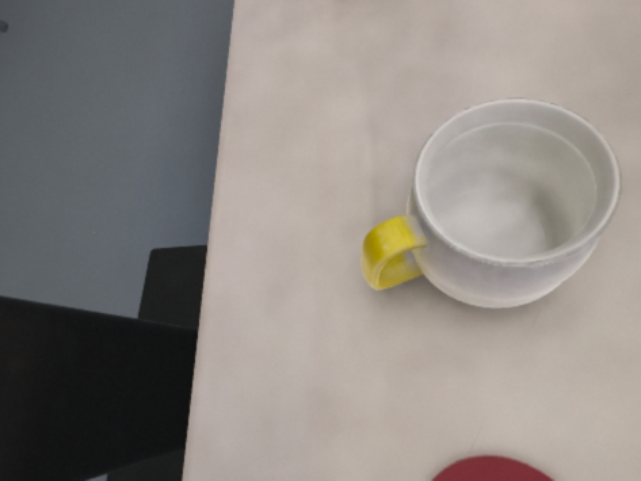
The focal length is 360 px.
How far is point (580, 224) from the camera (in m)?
0.19
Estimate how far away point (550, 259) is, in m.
0.14
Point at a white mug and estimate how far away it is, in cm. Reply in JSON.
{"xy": [550, 184], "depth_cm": 21.5}
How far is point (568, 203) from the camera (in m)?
0.21
